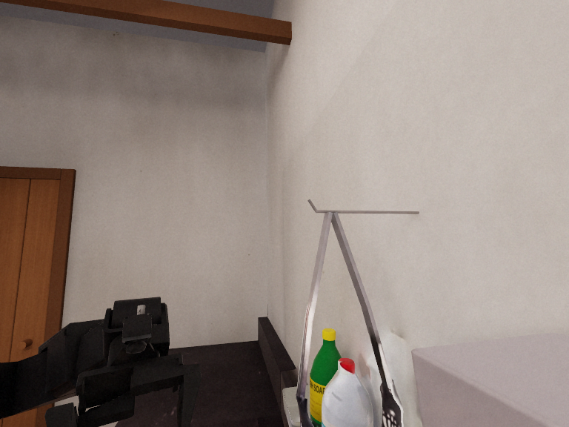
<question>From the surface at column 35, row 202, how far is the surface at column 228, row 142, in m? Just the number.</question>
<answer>1.2</answer>
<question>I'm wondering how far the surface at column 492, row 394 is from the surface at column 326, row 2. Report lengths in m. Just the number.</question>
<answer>0.9</answer>
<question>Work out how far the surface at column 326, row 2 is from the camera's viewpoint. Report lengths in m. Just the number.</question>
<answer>0.7</answer>
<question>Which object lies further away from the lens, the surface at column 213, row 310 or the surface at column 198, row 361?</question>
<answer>surface at column 213, row 310</answer>
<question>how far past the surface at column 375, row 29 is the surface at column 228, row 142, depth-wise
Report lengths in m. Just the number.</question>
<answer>1.4</answer>
